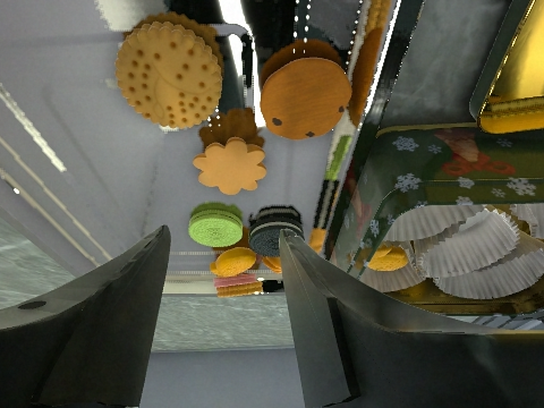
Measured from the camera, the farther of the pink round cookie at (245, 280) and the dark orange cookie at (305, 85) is the pink round cookie.
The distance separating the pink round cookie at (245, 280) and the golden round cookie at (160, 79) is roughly 8in.
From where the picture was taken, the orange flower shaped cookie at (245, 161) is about 6in away.
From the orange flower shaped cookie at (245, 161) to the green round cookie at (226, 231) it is 3in.
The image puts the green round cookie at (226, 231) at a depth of 9in.
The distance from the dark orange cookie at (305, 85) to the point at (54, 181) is 7in.
